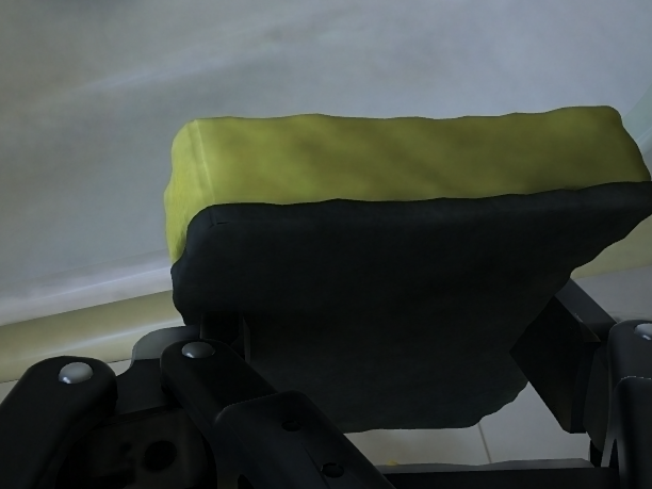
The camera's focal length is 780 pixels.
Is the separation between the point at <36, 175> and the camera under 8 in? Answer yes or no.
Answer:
No.
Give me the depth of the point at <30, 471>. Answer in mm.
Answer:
~91 mm.
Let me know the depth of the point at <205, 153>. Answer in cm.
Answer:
~11.1 cm.
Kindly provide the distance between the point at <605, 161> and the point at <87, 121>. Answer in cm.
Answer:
~36.7 cm.
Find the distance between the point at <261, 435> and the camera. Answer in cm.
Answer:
~9.2 cm.
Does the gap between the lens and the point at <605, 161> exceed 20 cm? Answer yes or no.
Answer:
No.
